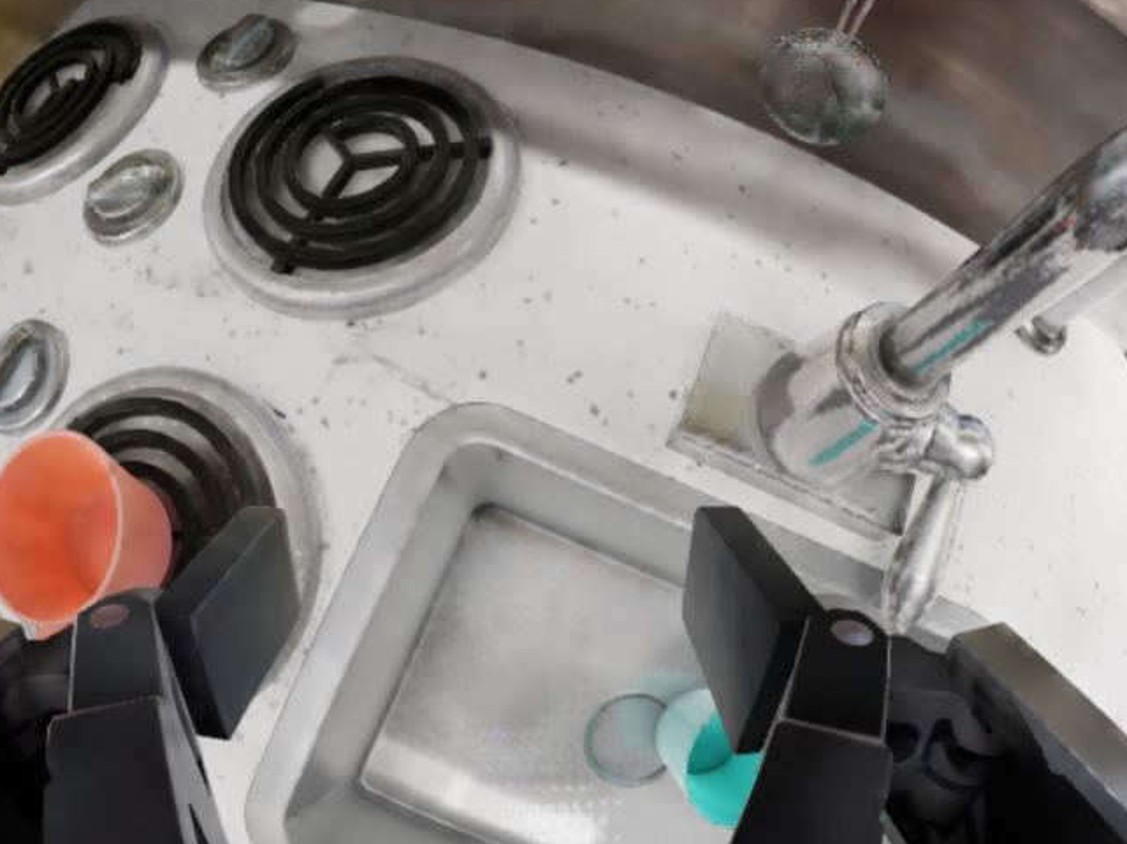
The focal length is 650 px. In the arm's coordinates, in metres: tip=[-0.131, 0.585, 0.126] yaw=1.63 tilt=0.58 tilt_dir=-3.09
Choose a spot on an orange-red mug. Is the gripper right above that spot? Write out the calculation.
Orange-red mug: pixel (37, 565)
Where the gripper would land: (500, 586)
Gap right in the image ≈ -0.151 m
Gap up in the image ≈ -0.006 m (as if seen from straight overhead; perspective puts the point's pixel above the landing spot)
Image right, in the arm's axes = (cos(yaw), sin(yaw)) = (cos(1.63), sin(1.63)) = (-0.059, 0.998)
Image up, in the arm's axes = (-sin(yaw), cos(yaw)) = (-0.998, -0.059)
Move = gap right × image right + gap up × image up = -0.151 × (-0.059, 0.998) + (-0.006) × (-0.998, -0.059) = (0.015, -0.150) m
New position = tip + move = (-0.131, 0.585) + (0.015, -0.150) = (-0.116, 0.435) m
Length of the move = √(0.015² + (-0.150)²) = 0.151 m
Lined up (within 0.02 m)? 0.151 ≥ 0.02, so no
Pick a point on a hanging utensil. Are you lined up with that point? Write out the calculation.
Hanging utensil: pixel (799, 74)
Where the gripper would land: (500, 586)
Gap right in the image ≈ 0.093 m
Gap up in the image ≈ 0.144 m
Image right, in the arm's axes = (cos(yaw), sin(yaw)) = (cos(1.63), sin(1.63)) = (-0.059, 0.998)
Image up, in the arm's axes = (-sin(yaw), cos(yaw)) = (-0.998, -0.059)
Move = gap right × image right + gap up × image up = 0.093 × (-0.059, 0.998) + 0.144 × (-0.998, -0.059) = (-0.149, 0.084) m
New position = tip + move = (-0.131, 0.585) + (-0.149, 0.084) = (-0.280, 0.669) m
Length of the move = √((-0.149)² + 0.084²) = 0.171 m
Lined up (within 0.02 m)? 0.171 ≥ 0.02, so no
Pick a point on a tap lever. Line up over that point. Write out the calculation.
Tap lever: pixel (925, 549)
Where the gripper would land: (500, 586)
Gap right in the image ≈ 0.134 m
Gap up in the image ≈ 0.002 m
Image right, in the arm's axes = (cos(yaw), sin(yaw)) = (cos(1.63), sin(1.63)) = (-0.059, 0.998)
Image up, in the arm's axes = (-sin(yaw), cos(yaw)) = (-0.998, -0.059)
Move = gap right × image right + gap up × image up = 0.134 × (-0.059, 0.998) + 0.002 × (-0.998, -0.059) = (-0.010, 0.134) m
New position = tip + move = (-0.131, 0.585) + (-0.010, 0.134) = (-0.141, 0.719) m
Length of the move = √((-0.010)² + 0.134²) = 0.134 m
Lined up before the move (within 0.02 m)? 0.134 ≥ 0.02, so no
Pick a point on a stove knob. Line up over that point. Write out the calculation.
Stove knob: pixel (139, 185)
Where the gripper would land: (500, 586)
Gap right in the image ≈ -0.159 m
Gap up in the image ≈ 0.158 m
Image right, in the arm's axes = (cos(yaw), sin(yaw)) = (cos(1.63), sin(1.63)) = (-0.059, 0.998)
Image up, in the arm's axes = (-sin(yaw), cos(yaw)) = (-0.998, -0.059)
Move = gap right × image right + gap up × image up = -0.159 × (-0.059, 0.998) + 0.158 × (-0.998, -0.059) = (-0.148, -0.168) m
New position = tip + move = (-0.131, 0.585) + (-0.148, -0.168) = (-0.279, 0.417) m
Length of the move = √((-0.148)² + (-0.168)²) = 0.224 m
Lined up before the move (within 0.02 m)? 0.224 ≥ 0.02, so no
